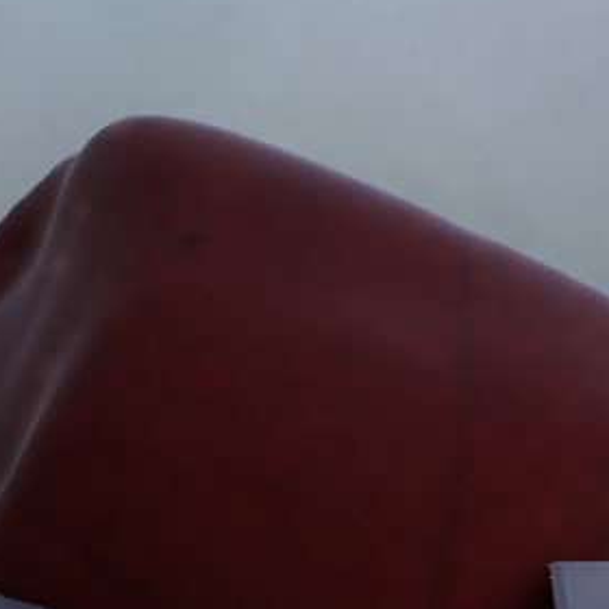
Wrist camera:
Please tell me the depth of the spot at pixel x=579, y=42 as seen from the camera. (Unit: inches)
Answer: I'd say 10.9 in.
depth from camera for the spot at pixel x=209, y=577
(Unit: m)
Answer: I'd say 0.098 m.
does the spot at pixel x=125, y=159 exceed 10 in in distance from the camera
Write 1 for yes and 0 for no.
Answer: 0
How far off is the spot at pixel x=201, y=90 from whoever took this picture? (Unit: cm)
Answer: That's 28.3 cm.
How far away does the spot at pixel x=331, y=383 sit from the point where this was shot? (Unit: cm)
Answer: Roughly 11.1 cm.
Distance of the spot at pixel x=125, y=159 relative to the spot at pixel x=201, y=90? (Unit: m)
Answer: Estimated: 0.139 m.
